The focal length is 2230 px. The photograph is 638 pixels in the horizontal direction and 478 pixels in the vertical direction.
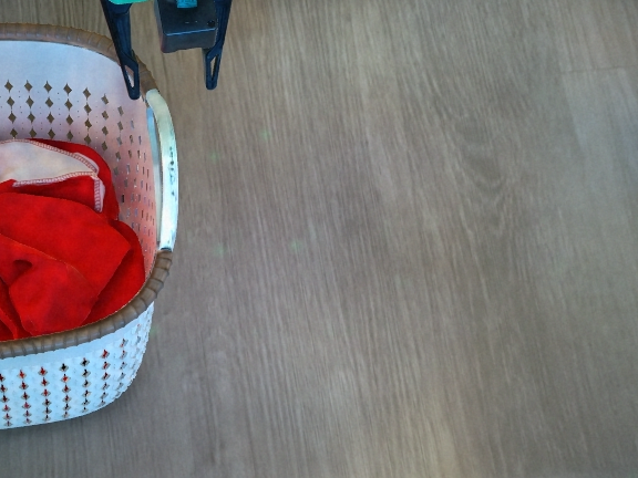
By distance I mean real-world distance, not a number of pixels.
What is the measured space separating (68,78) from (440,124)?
0.279 m

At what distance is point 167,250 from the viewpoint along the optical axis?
1.310 metres

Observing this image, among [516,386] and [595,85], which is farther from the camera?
[595,85]

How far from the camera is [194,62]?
157.0 cm

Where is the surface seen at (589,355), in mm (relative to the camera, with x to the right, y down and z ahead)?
(177, 77, 1460)

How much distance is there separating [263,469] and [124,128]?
0.237m

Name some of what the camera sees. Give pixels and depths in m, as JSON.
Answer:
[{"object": "laundry basket", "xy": [75, 47], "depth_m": 1.392}]

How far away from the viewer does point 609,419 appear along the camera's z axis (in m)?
1.436

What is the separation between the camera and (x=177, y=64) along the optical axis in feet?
5.147

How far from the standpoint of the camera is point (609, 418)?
143.7 centimetres

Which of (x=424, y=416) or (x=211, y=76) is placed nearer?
(x=211, y=76)

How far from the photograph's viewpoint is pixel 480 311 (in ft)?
4.836

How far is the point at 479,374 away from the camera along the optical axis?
4.755 ft

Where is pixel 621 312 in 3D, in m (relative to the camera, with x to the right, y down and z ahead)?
(0.201, 0.049, 1.479)

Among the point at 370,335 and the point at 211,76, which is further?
the point at 370,335

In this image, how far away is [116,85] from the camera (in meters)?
1.405

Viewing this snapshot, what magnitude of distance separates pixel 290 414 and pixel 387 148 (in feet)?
0.713

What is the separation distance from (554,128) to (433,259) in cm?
13.9
